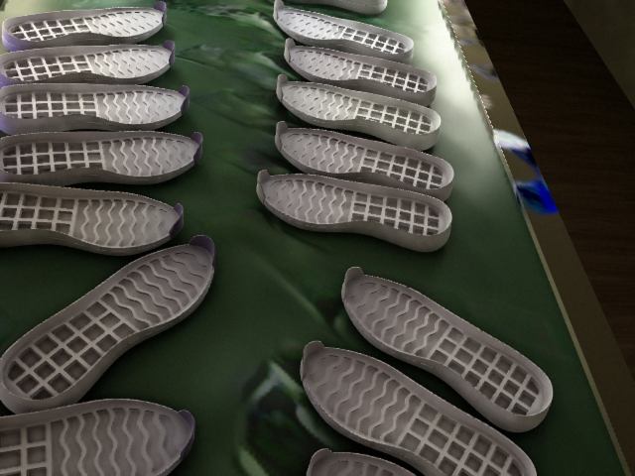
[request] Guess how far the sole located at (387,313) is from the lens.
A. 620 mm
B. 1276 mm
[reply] A
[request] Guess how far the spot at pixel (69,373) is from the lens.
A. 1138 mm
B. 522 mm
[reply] B
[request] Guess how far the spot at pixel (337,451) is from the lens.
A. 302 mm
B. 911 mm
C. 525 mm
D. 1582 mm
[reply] C
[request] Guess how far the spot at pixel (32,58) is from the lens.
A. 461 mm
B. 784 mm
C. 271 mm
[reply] B
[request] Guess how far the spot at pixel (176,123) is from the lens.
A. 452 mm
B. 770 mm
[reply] B
